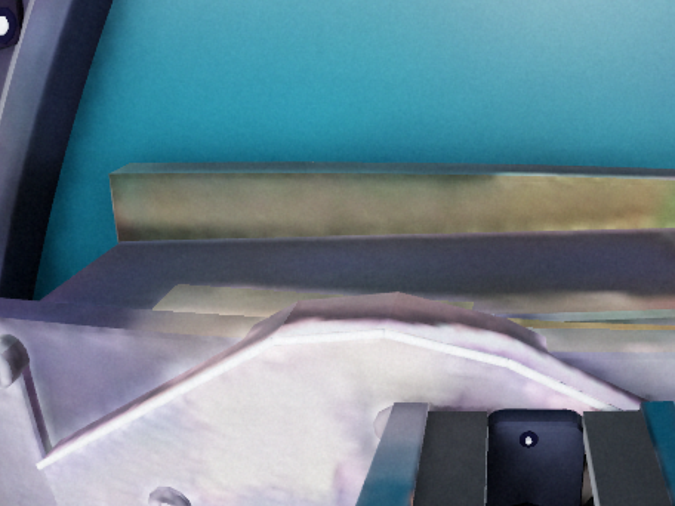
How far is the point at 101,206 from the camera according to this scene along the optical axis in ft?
0.614

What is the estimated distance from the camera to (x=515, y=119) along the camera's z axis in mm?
156

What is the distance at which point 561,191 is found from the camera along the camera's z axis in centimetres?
14.2

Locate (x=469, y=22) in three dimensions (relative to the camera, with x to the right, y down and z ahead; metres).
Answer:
(0.028, -0.051, 0.151)

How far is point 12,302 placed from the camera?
0.117m

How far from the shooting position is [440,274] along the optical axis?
12.8 centimetres

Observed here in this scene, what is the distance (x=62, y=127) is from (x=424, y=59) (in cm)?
9.5

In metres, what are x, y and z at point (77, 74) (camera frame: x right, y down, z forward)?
(-0.068, -0.044, 0.170)

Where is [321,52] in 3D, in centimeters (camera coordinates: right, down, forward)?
(-0.5, -4.6, 16.0)

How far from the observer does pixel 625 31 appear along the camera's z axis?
0.143m

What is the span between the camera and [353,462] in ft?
0.312

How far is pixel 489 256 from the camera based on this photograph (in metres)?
0.134

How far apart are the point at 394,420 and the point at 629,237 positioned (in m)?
0.078

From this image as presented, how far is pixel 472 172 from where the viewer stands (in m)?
0.148
